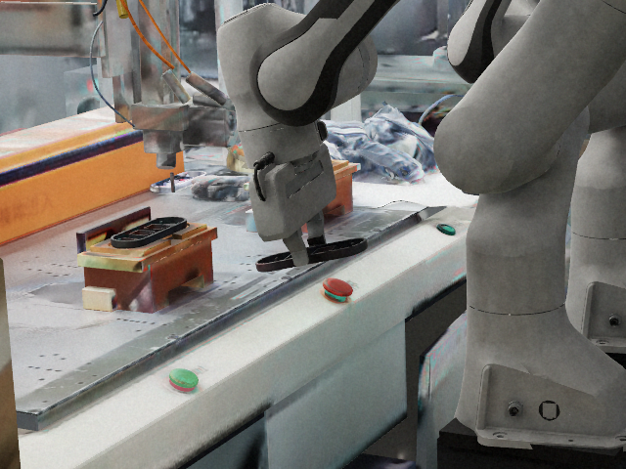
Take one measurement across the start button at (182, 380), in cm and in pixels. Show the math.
Physical size ~ 3.3 cm
Edge pixels: (169, 380), (198, 380)
Size in pixels = 198 - 169 = 29 px
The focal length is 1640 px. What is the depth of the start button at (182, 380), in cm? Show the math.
Depth = focal length * physical size / size in pixels = 1640 * 3.3 / 29 = 186.6 cm
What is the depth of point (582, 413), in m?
1.783
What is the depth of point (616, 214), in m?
2.093
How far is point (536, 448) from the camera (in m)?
1.782
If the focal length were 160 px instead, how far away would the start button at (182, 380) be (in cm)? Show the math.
Depth = focal length * physical size / size in pixels = 160 * 3.3 / 29 = 18.2 cm
